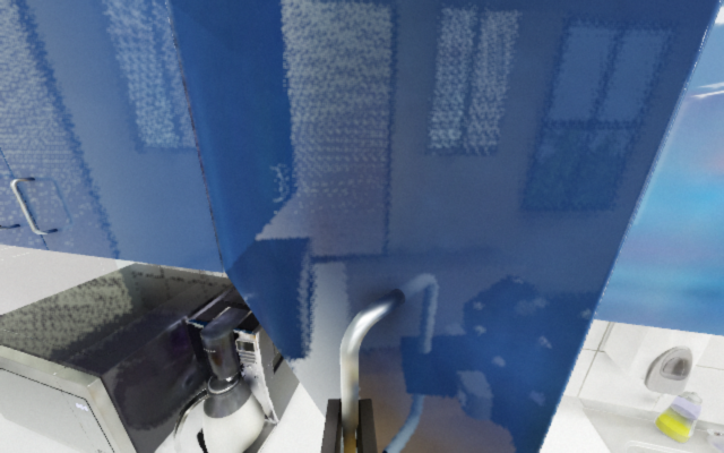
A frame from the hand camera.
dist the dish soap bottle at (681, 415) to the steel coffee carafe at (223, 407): 1237 mm
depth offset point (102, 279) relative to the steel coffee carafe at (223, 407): 254 mm
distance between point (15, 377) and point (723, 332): 1289 mm
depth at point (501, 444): 70 mm
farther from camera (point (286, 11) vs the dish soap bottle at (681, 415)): the dish soap bottle at (681, 415)
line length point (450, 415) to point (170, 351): 800 mm
